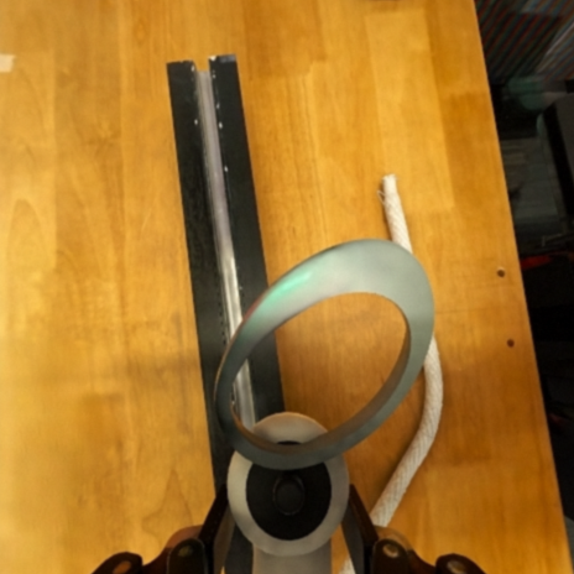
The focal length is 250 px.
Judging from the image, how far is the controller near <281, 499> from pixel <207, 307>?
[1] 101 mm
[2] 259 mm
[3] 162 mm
3

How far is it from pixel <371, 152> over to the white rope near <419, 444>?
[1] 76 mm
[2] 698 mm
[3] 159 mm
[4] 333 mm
4

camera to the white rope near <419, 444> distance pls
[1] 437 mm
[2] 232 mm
2

